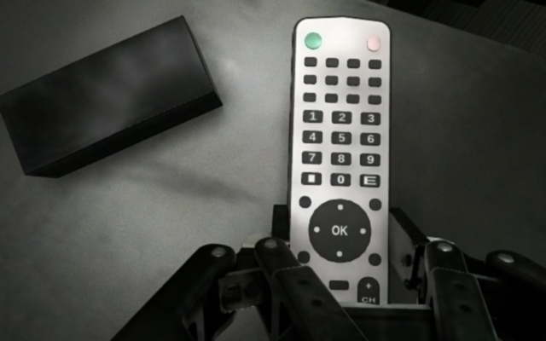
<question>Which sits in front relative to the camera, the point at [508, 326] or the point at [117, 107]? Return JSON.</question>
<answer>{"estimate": "point at [508, 326]"}</answer>
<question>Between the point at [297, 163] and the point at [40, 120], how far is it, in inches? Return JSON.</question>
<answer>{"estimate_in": 6.4}</answer>
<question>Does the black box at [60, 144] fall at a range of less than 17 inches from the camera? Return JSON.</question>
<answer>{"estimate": true}</answer>
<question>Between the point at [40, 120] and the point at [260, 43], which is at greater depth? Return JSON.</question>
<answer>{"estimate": "point at [260, 43]"}</answer>
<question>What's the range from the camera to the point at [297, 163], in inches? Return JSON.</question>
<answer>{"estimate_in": 6.3}</answer>
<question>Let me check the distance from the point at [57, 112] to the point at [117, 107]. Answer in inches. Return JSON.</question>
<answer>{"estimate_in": 1.5}</answer>
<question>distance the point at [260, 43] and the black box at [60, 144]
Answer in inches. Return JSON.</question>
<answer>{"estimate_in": 5.7}</answer>
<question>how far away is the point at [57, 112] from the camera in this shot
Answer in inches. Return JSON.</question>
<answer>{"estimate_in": 8.1}</answer>
